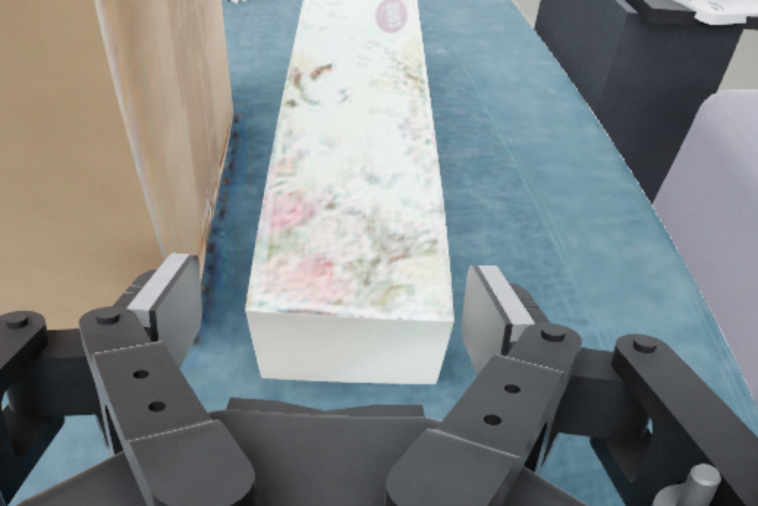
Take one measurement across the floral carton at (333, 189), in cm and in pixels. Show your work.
True span ≈ 5.8 cm
Edges: (265, 189), (440, 189)
Span in the image = 440 - 265 = 175 px
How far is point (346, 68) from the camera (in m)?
0.24
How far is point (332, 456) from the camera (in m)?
0.07
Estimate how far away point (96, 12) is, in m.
0.10
